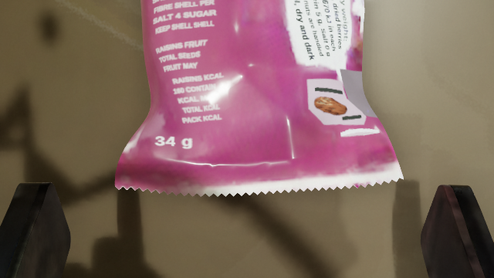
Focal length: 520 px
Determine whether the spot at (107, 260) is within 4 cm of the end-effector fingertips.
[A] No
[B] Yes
[A]
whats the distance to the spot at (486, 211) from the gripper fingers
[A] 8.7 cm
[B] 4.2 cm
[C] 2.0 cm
[A]
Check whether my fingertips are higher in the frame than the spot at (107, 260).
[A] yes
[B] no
[A]
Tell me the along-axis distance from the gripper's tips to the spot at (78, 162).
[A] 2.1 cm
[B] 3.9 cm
[B]
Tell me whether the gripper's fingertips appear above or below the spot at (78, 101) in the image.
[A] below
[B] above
[A]
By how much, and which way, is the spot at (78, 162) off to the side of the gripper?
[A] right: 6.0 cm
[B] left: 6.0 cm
[B]
